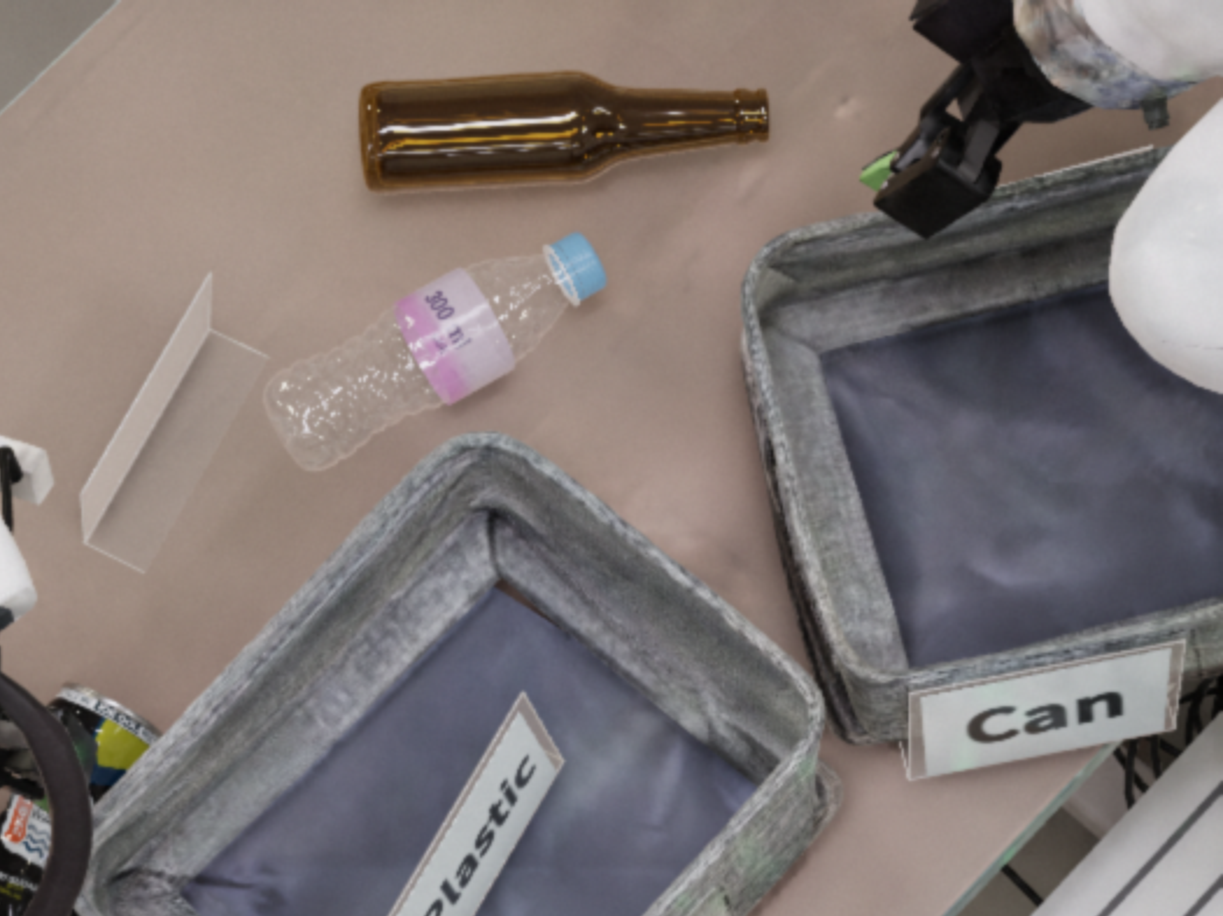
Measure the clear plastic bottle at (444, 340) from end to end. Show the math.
Real span ≈ 15.5 cm
Edge pixels: (279, 435), (565, 272)
Apparent span = sqrt((565 - 279)^2 + (435 - 272)^2) = 329 px
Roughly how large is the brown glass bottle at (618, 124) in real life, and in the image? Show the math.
Real span ≈ 19.3 cm
Edge pixels: (359, 138), (768, 116)
Apparent span = sqrt((768 - 359)^2 + (138 - 116)^2) = 410 px
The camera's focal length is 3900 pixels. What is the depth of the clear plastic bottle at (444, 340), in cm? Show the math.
Distance = focal length * real span / apparent span = 3900 * 15.5 / 329 = 183.7 cm
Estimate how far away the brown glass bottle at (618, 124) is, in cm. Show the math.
Distance = focal length * real span / apparent span = 3900 * 19.3 / 410 = 183.6 cm
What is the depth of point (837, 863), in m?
1.754
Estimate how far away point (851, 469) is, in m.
1.807
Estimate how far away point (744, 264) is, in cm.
184.9
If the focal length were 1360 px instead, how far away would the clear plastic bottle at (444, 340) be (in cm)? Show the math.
Distance = focal length * real span / apparent span = 1360 * 15.5 / 329 = 64.1 cm
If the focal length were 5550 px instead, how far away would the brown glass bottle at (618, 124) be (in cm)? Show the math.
Distance = focal length * real span / apparent span = 5550 * 19.3 / 410 = 261.3 cm
